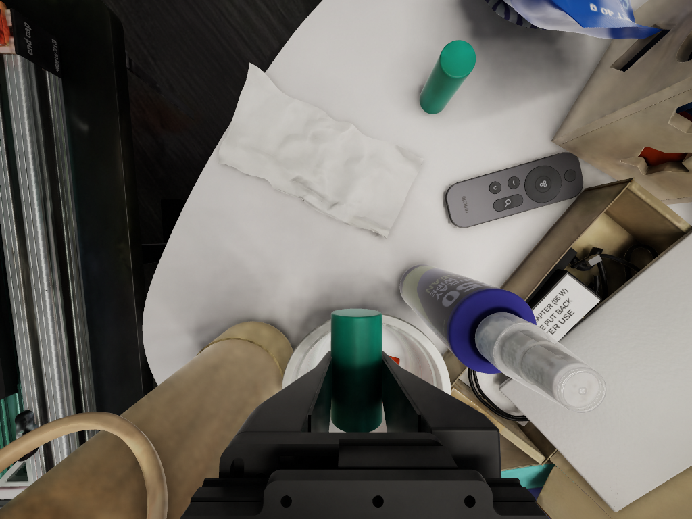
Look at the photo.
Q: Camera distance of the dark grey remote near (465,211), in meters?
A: The depth is 0.265 meters.
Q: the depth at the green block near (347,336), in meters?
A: The depth is 0.130 meters.
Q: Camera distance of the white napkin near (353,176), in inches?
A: 10.4 inches or so.
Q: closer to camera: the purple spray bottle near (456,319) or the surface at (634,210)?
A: The purple spray bottle near (456,319) is nearer.
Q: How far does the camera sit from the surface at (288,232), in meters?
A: I'd estimate 0.276 meters.
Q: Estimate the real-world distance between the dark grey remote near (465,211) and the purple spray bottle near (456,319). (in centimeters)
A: I get 16.4 centimeters.
